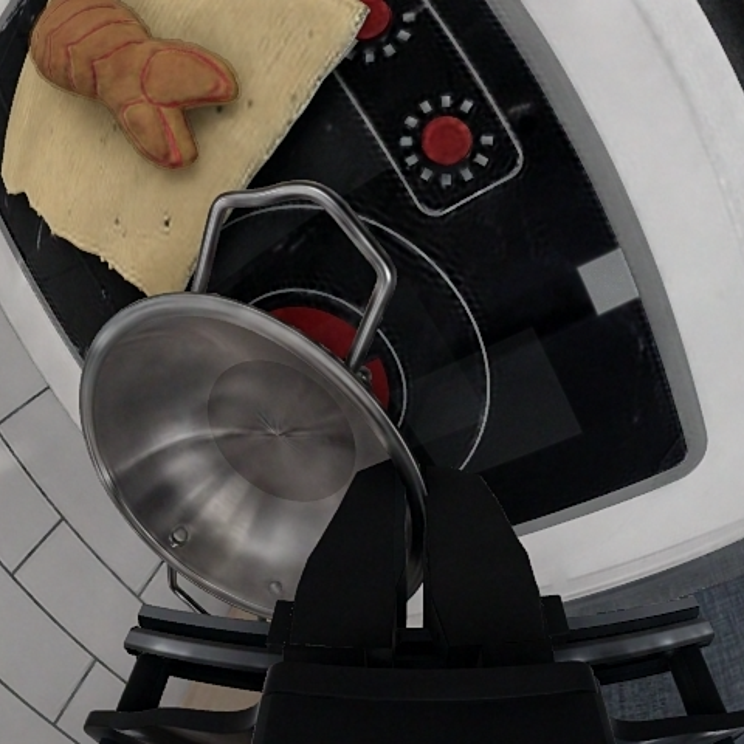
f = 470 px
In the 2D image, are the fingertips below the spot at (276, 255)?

Yes.

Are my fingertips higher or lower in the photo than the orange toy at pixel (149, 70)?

In the photo, the fingertips appear lower than the orange toy at pixel (149, 70).

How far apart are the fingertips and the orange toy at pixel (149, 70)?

0.12 m from the fingertips.

